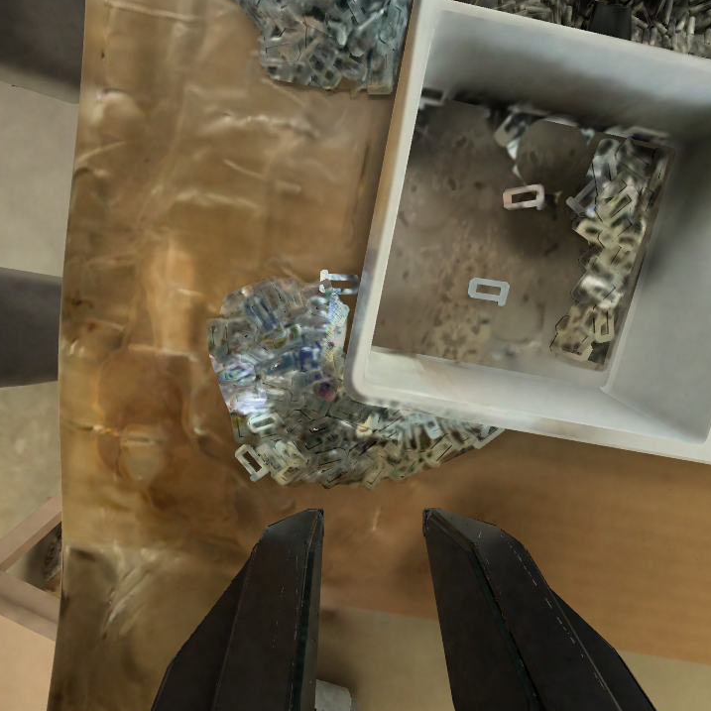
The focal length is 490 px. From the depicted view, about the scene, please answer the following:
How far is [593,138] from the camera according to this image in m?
0.134

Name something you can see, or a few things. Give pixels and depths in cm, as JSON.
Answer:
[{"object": "white compartment tray", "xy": [458, 354], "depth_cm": 14.6}, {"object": "loose wafer", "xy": [472, 287], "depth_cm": 14.0}]

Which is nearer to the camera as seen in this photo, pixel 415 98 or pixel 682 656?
pixel 415 98

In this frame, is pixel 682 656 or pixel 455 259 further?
pixel 682 656

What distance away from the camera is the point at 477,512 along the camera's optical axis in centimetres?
15.9

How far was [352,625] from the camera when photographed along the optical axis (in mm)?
167

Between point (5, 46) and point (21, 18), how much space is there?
2.2 centimetres

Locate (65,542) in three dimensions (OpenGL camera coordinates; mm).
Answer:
(-95, -61, -159)

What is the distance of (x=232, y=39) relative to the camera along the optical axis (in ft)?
0.425

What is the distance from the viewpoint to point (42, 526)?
721 mm

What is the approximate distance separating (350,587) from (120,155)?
15.1cm

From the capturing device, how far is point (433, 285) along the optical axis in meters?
0.141

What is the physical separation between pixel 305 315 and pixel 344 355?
0.017m

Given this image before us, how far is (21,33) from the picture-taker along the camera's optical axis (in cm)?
33.2

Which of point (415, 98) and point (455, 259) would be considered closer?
point (415, 98)

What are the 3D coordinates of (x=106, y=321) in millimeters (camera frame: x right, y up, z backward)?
(-74, 10, -144)

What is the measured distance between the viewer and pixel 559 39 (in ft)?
0.306

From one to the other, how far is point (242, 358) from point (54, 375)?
34.6cm
